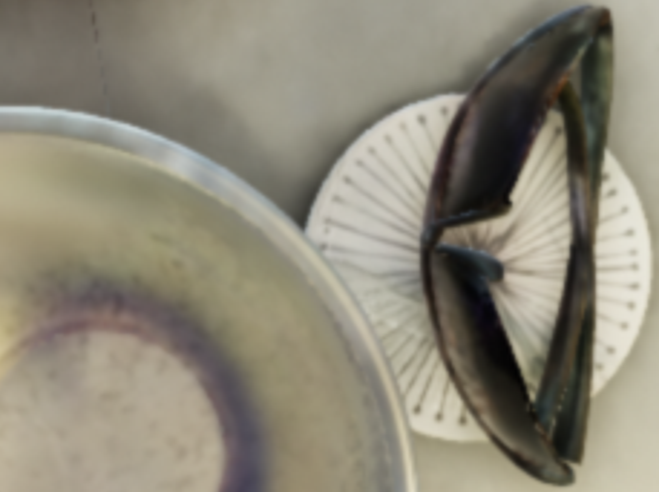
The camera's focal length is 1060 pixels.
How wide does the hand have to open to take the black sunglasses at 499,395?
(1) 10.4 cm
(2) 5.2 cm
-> 2
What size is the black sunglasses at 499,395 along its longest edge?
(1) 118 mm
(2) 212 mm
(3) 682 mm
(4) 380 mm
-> 1
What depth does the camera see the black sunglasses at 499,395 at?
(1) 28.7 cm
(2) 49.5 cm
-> 1
